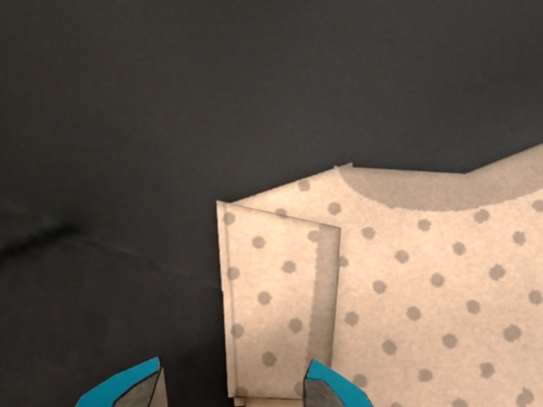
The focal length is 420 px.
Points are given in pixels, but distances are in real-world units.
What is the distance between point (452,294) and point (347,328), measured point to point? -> 2.7 inches
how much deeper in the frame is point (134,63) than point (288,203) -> 1.8 inches
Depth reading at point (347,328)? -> 10.2 inches
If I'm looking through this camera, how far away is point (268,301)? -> 10.4 inches
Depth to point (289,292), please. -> 10.4 inches
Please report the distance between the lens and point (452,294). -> 10.2 inches
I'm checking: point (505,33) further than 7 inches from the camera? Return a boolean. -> true
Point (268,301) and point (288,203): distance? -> 2.6 inches
